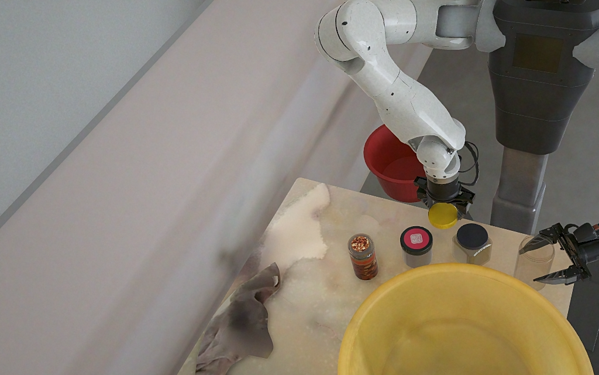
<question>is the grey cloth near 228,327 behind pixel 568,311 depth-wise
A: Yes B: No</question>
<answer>B: No</answer>
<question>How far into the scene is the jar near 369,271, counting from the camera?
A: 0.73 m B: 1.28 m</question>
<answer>B: 1.28 m</answer>
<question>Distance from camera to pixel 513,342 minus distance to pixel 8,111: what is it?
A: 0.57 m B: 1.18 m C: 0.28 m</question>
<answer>C: 0.28 m</answer>
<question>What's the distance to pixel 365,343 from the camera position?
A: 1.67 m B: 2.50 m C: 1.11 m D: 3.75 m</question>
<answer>C: 1.11 m</answer>
